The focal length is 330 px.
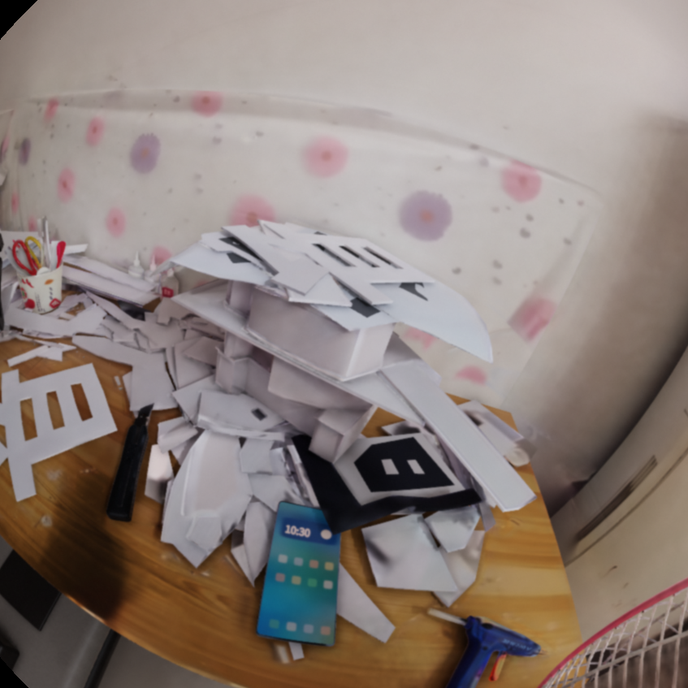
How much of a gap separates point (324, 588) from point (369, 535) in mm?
91

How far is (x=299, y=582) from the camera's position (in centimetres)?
27.1

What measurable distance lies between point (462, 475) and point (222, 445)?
35.2 centimetres

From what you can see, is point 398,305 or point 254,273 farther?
point 398,305

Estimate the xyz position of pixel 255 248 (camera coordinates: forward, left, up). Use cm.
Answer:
(36.8, 10.5, 11.2)

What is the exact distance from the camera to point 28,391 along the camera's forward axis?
34.5 cm

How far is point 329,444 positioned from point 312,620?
0.214 meters

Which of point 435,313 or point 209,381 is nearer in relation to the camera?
point 435,313

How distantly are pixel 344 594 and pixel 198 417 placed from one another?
0.932 feet

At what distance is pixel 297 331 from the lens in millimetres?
329

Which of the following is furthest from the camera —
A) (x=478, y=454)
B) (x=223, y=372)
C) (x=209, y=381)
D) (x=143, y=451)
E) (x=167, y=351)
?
(x=167, y=351)

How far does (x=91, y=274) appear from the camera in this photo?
619 millimetres

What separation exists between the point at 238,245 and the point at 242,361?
157 mm

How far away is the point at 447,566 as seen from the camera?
1.081ft

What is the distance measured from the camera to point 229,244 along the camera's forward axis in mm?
385

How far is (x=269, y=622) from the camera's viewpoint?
0.228m

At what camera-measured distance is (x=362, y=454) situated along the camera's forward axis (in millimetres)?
443

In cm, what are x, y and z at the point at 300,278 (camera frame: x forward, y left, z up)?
(32.8, 4.4, 6.7)

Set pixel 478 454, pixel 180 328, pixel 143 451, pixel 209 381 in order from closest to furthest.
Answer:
1. pixel 478 454
2. pixel 143 451
3. pixel 209 381
4. pixel 180 328

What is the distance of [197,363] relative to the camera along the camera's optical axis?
520mm

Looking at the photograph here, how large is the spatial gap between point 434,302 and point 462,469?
10.58 inches

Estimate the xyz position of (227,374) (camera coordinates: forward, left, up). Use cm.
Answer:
(44.8, 16.7, -4.2)
